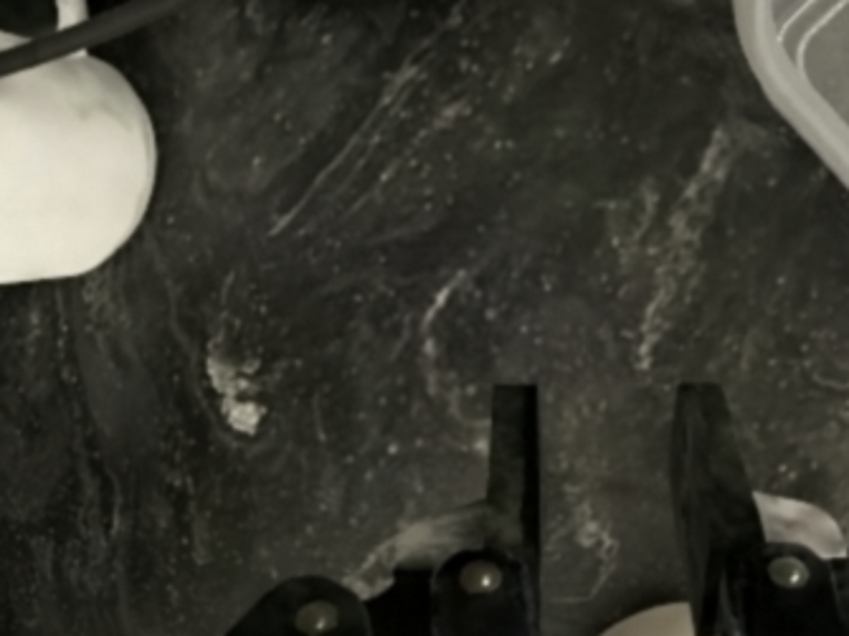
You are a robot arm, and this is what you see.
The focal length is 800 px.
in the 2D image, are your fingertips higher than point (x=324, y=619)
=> Yes.
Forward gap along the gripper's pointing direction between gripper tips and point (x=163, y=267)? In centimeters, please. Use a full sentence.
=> The approach-axis offset between the TCP and point (x=163, y=267) is 11.9 cm.
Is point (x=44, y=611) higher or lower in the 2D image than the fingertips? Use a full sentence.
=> In the 2D image, point (x=44, y=611) appears lower than the fingertips.
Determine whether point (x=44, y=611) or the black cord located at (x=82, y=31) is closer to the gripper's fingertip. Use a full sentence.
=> In the comparison of point (x=44, y=611) and the black cord located at (x=82, y=31), the gripper's nearest is the black cord located at (x=82, y=31).
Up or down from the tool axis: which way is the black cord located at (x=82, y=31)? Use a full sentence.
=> To aim directly at the black cord located at (x=82, y=31), the end effector must shift, in its own frame, up.
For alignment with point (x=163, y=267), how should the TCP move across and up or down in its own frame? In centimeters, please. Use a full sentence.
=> To line the gripper up with point (x=163, y=267) in its own frame, it should move 13.7 cm to the left and 2.9 cm down.
